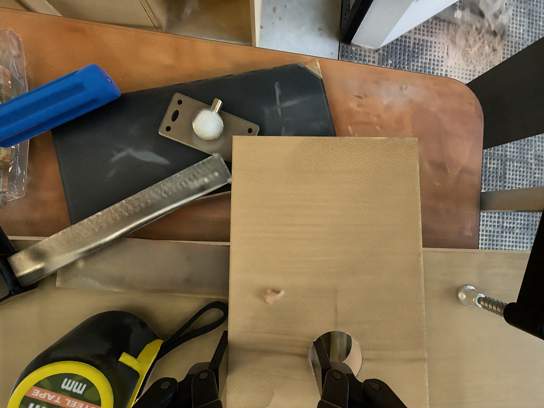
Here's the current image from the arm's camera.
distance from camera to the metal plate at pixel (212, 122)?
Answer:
152 mm
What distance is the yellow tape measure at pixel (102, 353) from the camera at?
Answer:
111 mm
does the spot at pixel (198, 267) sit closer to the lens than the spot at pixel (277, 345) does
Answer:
no
